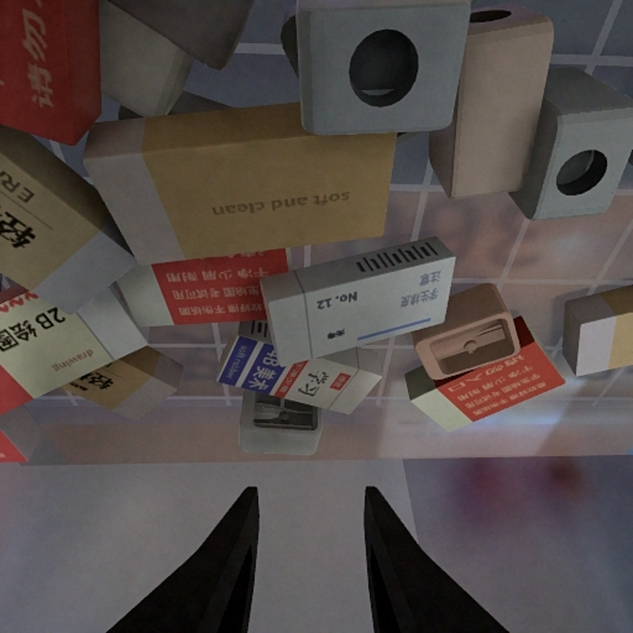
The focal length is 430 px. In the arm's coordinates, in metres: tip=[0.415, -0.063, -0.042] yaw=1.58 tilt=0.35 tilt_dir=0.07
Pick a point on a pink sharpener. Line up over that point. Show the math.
Pink sharpener: pixel (486, 324)
Where the gripper would land: (309, 379)
Gap right in the image ≈ 0.051 m
Gap up in the image ≈ 0.037 m
Image right, in the arm's axes = (cos(yaw), sin(yaw)) = (cos(1.58), sin(1.58)) = (-0.009, 1.000)
Image up, in the arm's axes = (-sin(yaw), cos(yaw)) = (-1.000, -0.009)
Move = gap right × image right + gap up × image up = 0.051 × (-0.009, 1.000) + 0.037 × (-1.000, -0.009) = (-0.037, 0.051) m
Target = tip + move = (0.415, -0.063) + (-0.037, 0.051) = (0.378, -0.012) m
Length of the move = √((-0.037)² + 0.051²) = 0.063 m
Lined up already (within 0.02 m)? 0.063 ≥ 0.02, so no
